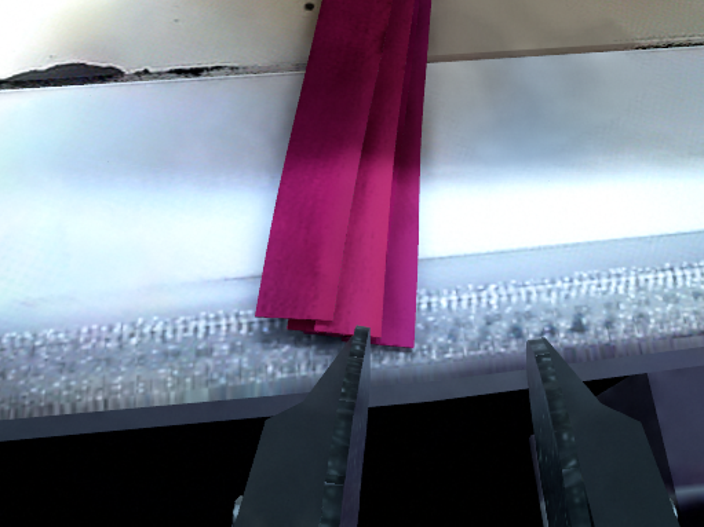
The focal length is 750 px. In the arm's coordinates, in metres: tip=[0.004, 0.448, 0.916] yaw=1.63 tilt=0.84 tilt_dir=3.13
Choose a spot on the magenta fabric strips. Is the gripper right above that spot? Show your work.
Magenta fabric strips: pixel (314, 205)
Going straight down, the gripper lands at: (383, 502)
Offset right in the picture ≈ -0.035 m
Offset up in the picture ≈ 0.060 m
Picture right, in the arm's axes = (cos(yaw), sin(yaw)) = (cos(1.63), sin(1.63)) = (-0.059, 0.998)
Picture up, in the arm's axes = (-sin(yaw), cos(yaw)) = (-0.998, -0.059)
Move = offset right × picture right + offset up × picture up = -0.035 × (-0.059, 0.998) + 0.060 × (-0.998, -0.059) = (-0.058, -0.038) m
New position = tip + move = (0.004, 0.448) + (-0.058, -0.038) = (-0.054, 0.410) m
Distance to move = √((-0.058)² + (-0.038)²) = 0.069 m
Lined up (within 0.02 m)? 0.069 ≥ 0.02, so no
